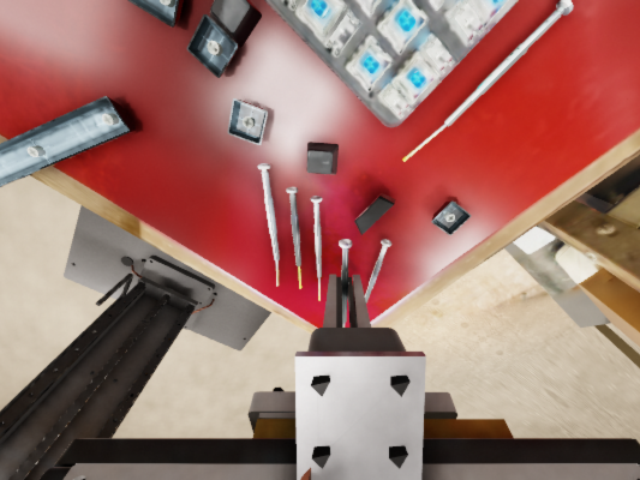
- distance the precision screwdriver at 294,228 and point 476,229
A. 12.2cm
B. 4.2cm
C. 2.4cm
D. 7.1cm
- A. 12.2cm
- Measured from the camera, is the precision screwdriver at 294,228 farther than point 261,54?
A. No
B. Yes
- B. Yes
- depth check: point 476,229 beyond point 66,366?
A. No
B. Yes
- A. No
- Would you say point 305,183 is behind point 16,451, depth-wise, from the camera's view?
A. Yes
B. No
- B. No
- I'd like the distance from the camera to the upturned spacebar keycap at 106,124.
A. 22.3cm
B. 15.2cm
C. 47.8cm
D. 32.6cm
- B. 15.2cm
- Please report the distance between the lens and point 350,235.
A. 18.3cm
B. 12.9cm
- A. 18.3cm
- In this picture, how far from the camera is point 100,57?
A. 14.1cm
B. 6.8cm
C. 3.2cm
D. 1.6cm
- A. 14.1cm
